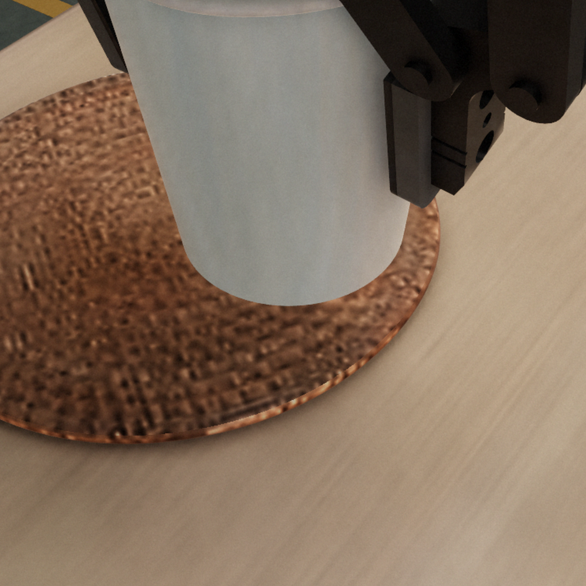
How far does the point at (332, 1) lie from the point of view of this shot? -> 16.0 centimeters
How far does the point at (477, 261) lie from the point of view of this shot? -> 29.8 centimeters
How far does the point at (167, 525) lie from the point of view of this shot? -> 24.1 centimeters
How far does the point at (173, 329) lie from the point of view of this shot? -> 27.6 centimeters
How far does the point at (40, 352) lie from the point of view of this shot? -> 27.2 centimeters
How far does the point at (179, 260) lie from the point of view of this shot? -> 29.4 centimeters
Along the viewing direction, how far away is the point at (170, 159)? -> 20.4 centimeters
